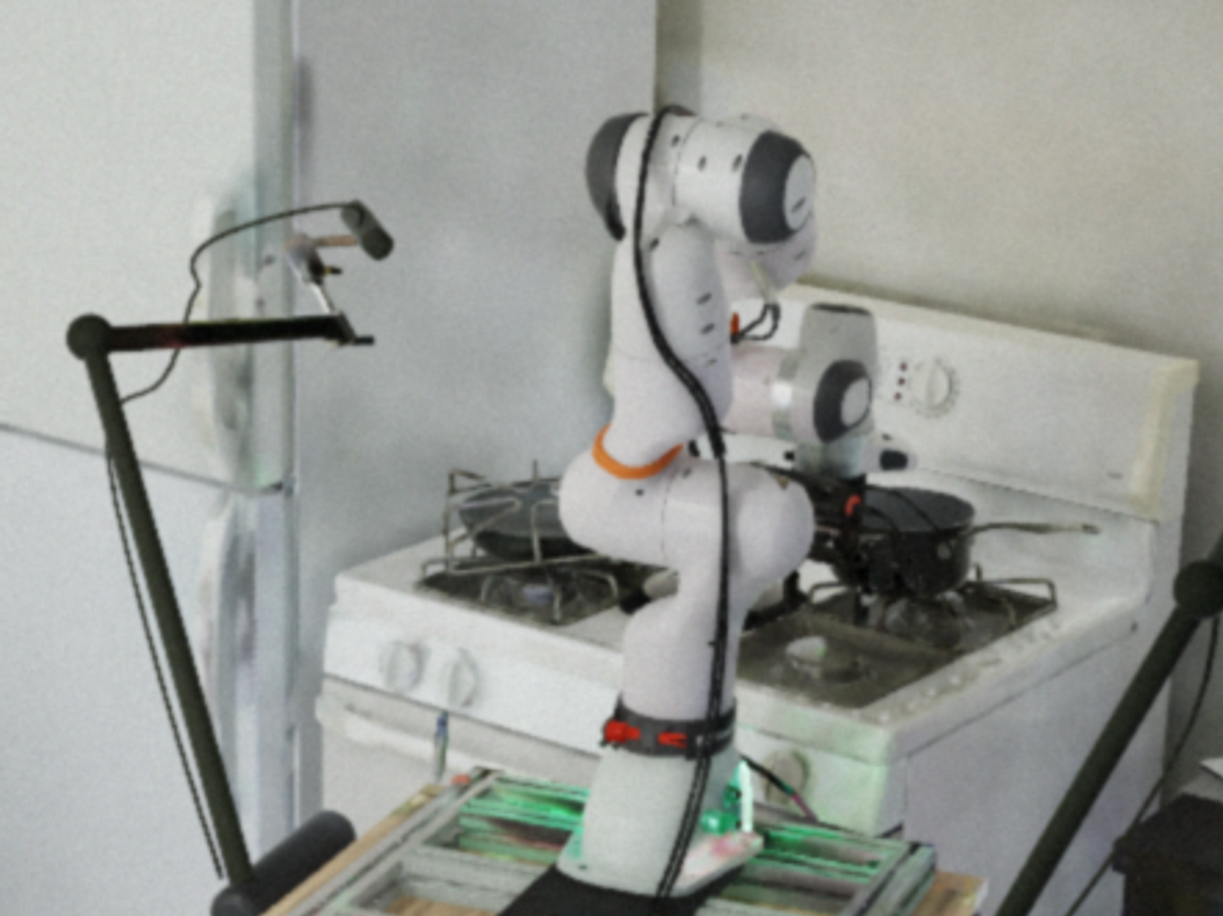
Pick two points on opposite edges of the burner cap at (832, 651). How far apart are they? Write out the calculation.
Actual size ≈ 8.2 cm
Edges: (785, 651), (860, 651)
Apparent size = 860 - 785 = 75 px
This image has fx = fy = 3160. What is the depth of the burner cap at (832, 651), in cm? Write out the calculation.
Depth = focal length × actual size / apparent size = 3160 × 8.2 / 75 = 345.5 cm
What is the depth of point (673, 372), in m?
2.891
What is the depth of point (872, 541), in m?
3.356
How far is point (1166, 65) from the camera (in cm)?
373.9
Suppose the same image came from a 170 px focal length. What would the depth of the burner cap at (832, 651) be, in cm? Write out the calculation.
Depth = focal length × actual size / apparent size = 170 × 8.2 / 75 = 18.6 cm
